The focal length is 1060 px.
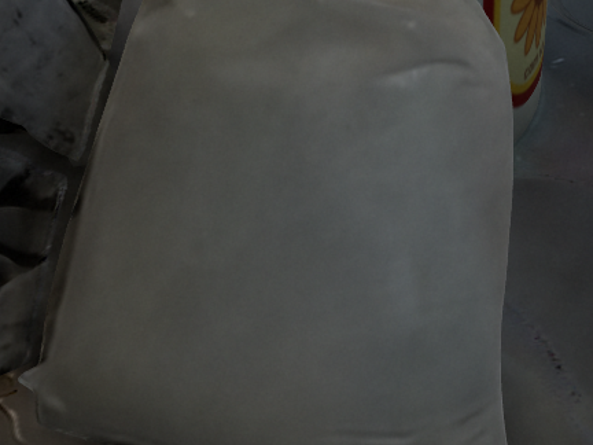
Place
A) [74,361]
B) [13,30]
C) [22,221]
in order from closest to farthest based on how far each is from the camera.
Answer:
1. [74,361]
2. [13,30]
3. [22,221]

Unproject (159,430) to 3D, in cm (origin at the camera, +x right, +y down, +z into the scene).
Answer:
(-4.1, 6.2, 32.0)

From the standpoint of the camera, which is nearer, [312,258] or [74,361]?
[312,258]

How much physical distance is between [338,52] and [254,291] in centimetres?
7.1

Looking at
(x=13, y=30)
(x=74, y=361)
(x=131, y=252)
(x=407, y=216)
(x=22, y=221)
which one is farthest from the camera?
(x=22, y=221)

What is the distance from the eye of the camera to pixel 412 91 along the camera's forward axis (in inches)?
10.95

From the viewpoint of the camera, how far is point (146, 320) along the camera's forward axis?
31.3cm

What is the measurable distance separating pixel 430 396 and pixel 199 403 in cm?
6.7

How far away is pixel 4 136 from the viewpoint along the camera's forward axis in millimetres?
432

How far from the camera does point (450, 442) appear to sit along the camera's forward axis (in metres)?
0.31

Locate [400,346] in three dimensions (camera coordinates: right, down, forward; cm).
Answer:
(2.9, 3.4, 29.1)

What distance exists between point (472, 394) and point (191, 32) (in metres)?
0.13

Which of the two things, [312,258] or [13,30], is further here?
[13,30]

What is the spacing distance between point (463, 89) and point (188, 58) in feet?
0.25

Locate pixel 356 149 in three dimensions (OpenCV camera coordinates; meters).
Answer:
(0.016, -0.019, 0.278)

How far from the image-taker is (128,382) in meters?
0.32

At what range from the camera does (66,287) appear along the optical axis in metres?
0.34

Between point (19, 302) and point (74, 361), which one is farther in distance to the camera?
point (19, 302)

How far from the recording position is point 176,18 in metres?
0.29

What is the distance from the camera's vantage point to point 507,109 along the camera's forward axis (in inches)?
12.27

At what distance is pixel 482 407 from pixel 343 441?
0.05m

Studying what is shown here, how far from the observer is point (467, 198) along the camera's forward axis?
298 mm

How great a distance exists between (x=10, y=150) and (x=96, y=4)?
5.85 inches
